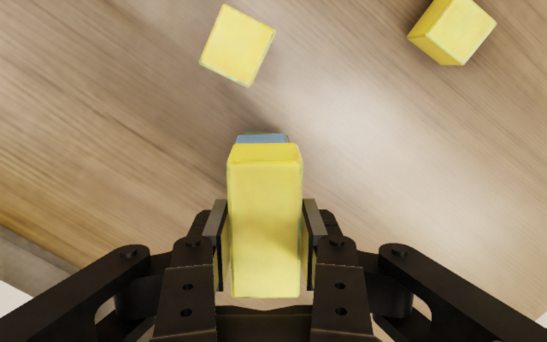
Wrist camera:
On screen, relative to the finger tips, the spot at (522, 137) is higher.
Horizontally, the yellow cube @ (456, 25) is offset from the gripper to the right.
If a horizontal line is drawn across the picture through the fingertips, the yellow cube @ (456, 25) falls above it.
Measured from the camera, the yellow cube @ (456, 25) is 201 millimetres away.
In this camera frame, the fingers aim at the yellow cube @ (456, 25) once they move up.
